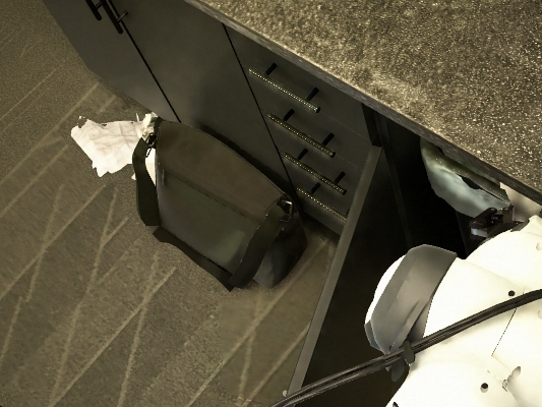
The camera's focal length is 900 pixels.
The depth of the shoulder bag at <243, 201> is 2.03 m.
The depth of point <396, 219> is 1.68 m.
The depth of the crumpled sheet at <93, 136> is 2.51 m.
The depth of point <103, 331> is 2.23 m.
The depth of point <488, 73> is 1.30 m.
